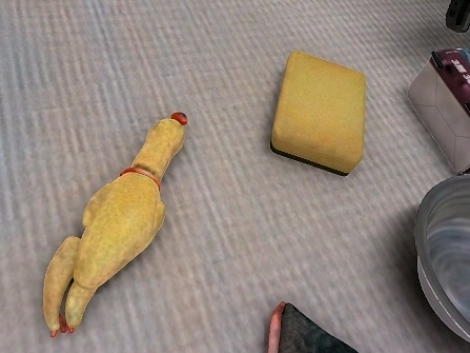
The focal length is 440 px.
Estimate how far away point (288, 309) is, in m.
0.271
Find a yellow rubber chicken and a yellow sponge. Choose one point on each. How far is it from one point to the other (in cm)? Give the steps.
Yellow rubber chicken: at (104, 249), depth ≈ 24.9 cm
Yellow sponge: at (330, 119), depth ≈ 33.8 cm
Difference across the image ≈ 17.0 cm
Depth difference = 33.8 - 24.9 = 8.9 cm
Straight-line distance = sqrt(difference across the image^2 + depth difference^2) = sqrt(17.0^2 + 8.9^2) = 19.2 cm
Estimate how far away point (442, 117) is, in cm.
37.4
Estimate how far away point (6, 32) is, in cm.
36.3
